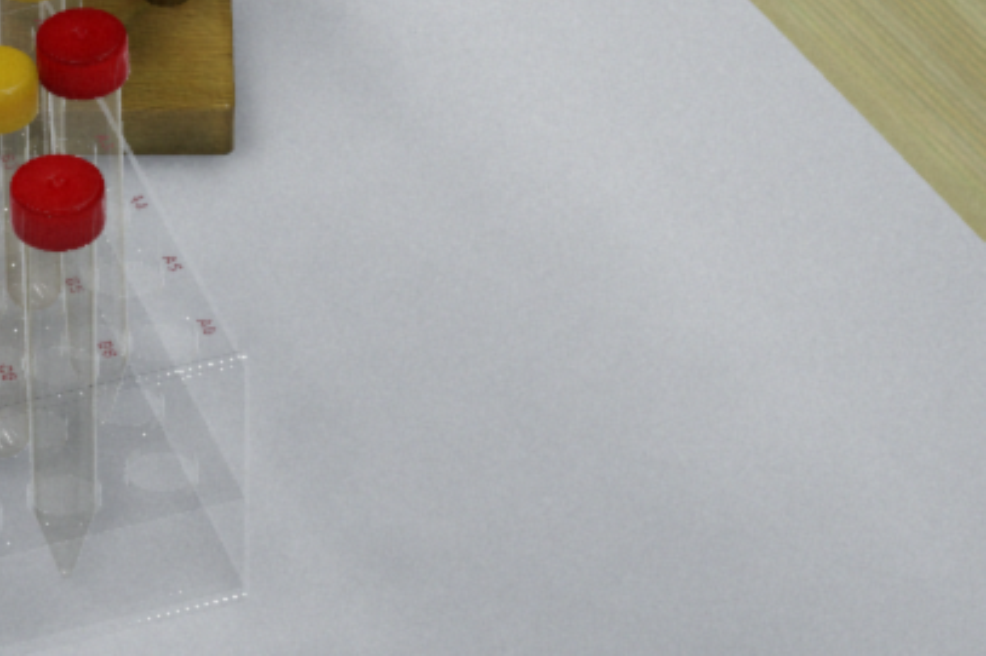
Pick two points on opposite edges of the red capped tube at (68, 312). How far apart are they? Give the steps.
True span ≈ 1.6 cm
Edge pixels: (24, 312), (96, 312)
Apparent span = 96 - 24 = 72 px
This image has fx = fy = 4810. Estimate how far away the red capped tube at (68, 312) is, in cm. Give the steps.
Depth = focal length × true span / apparent span = 4810 × 1.6 / 72 = 106.9 cm
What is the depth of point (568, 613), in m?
1.110
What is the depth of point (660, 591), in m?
1.115
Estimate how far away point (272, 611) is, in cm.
111.3
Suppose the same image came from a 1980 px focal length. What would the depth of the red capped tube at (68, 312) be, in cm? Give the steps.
Depth = focal length × true span / apparent span = 1980 × 1.6 / 72 = 44.0 cm
